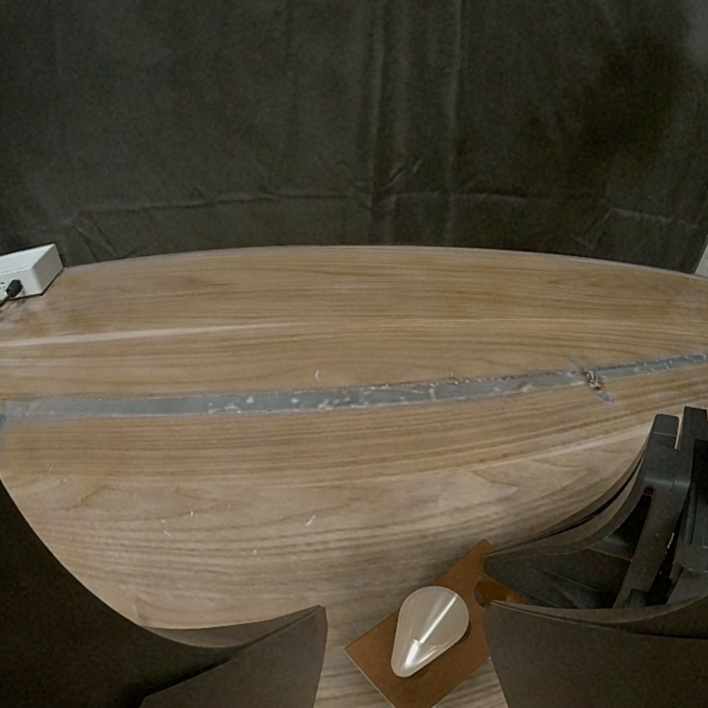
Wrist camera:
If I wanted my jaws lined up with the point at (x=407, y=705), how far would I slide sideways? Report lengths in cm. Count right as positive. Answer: +0.5
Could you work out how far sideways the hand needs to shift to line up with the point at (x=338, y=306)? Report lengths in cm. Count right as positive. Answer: -5.2
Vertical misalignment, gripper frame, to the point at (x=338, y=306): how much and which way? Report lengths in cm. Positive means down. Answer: -7.0
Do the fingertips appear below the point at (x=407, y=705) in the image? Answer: No.
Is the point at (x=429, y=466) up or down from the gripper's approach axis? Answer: down
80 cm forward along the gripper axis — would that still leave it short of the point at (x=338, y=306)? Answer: No.
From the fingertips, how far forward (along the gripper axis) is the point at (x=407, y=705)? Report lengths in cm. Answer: 1.3
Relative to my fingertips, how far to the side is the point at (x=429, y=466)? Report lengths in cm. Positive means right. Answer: +2.8
